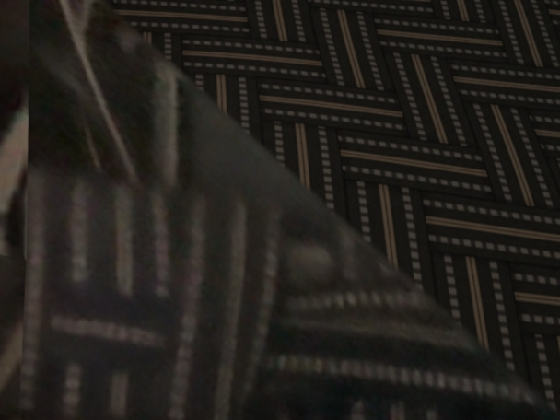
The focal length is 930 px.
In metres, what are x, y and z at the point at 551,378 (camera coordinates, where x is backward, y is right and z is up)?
(-0.520, 0.152, -0.094)

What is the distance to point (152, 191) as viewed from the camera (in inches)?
20.63

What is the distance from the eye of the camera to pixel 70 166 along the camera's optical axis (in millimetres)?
529

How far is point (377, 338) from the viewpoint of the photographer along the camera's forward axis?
50.2 centimetres

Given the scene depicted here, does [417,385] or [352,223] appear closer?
[417,385]

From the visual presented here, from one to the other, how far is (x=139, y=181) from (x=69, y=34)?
0.587 ft

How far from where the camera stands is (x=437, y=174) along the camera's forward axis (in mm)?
598

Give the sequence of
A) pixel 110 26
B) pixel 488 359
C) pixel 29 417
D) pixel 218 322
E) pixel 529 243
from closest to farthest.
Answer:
1. pixel 29 417
2. pixel 218 322
3. pixel 488 359
4. pixel 529 243
5. pixel 110 26

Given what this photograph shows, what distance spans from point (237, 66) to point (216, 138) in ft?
0.290

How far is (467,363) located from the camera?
1.676 feet

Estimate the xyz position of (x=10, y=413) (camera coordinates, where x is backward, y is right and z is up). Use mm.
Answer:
(-416, -121, -91)

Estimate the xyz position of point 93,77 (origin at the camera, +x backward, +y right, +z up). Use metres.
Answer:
(-0.613, -0.123, 0.087)

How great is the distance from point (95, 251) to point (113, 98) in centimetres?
14.6

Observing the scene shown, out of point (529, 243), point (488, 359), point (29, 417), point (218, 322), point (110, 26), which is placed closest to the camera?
point (29, 417)

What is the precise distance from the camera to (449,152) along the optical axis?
616mm

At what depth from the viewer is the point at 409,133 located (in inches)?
24.47

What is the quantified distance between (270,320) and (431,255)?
0.386 feet

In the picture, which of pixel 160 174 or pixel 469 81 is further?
pixel 469 81

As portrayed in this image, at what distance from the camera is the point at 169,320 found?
0.470 metres

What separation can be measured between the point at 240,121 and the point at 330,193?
0.263 feet

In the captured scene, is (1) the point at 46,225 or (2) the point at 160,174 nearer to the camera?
(1) the point at 46,225

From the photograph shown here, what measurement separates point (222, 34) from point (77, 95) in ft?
0.426

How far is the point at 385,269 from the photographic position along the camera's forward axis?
532 millimetres
